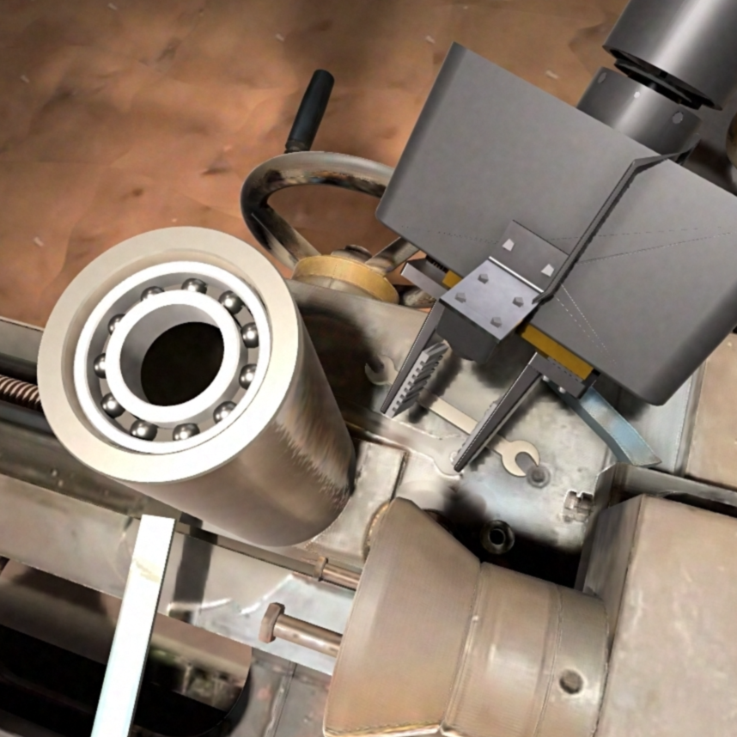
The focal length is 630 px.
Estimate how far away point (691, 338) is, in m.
0.22
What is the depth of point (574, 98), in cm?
126.5
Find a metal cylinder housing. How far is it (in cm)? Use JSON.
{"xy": [252, 487], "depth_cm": 22.8}
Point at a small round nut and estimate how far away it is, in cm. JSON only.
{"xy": [500, 526], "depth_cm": 35.4}
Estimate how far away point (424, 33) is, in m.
1.36
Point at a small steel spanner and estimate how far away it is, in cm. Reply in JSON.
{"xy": [504, 452], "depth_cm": 36.8}
